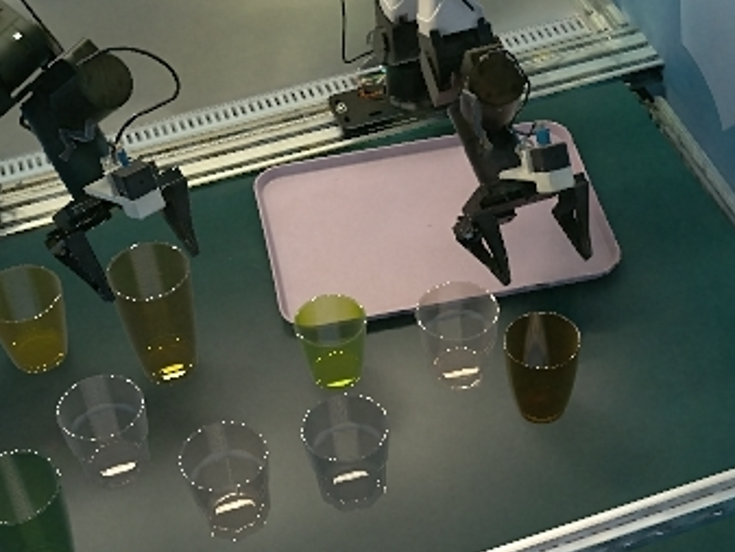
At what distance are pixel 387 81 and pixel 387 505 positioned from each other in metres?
0.609

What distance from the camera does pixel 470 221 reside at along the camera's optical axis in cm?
163.8

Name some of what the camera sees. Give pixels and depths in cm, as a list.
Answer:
- tall green glass (27, 511): 148.8 cm
- small green glass (334, 324): 166.3 cm
- clear glass (219, 457): 153.3 cm
- tall amber glass (169, 354): 163.2 cm

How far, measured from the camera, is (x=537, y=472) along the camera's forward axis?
1.555 meters

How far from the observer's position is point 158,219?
1858 millimetres

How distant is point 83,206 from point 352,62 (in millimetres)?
536

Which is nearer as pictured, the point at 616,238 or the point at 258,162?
the point at 616,238

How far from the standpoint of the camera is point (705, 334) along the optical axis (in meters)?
1.668

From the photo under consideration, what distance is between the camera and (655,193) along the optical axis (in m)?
1.831

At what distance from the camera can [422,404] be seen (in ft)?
5.342

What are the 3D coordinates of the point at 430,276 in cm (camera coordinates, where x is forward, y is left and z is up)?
(175.6, -7.0, 0.0)

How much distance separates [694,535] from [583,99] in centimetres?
66.4

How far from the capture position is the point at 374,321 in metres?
1.717

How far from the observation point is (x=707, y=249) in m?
1.759

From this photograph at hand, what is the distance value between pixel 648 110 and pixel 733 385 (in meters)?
0.474

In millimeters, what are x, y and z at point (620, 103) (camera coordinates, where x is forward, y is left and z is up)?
(1950, -311, 211)

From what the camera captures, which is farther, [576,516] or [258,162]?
[258,162]
